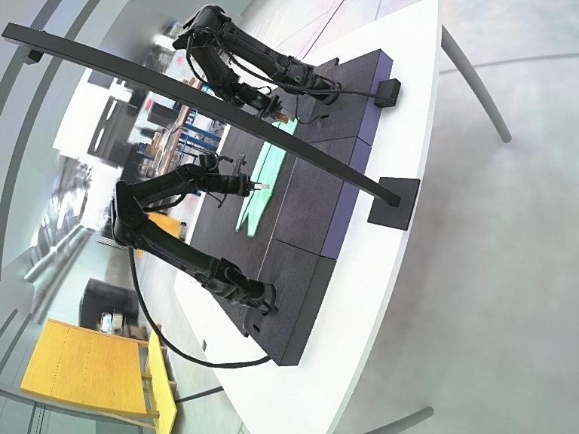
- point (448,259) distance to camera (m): 1.07
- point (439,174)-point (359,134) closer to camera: point (359,134)
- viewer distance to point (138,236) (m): 0.54
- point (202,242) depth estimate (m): 1.43
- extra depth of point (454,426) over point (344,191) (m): 0.17
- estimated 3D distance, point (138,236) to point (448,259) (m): 1.14
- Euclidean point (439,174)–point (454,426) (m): 1.14
